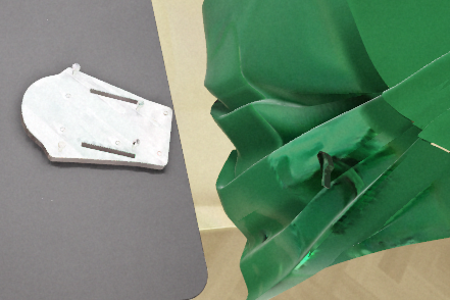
Measured from the camera, the pale mounting plate located at (x=61, y=128) is 40.7 inches away.
The longest measurement of the pale mounting plate located at (x=61, y=128) is around 11.0 inches.
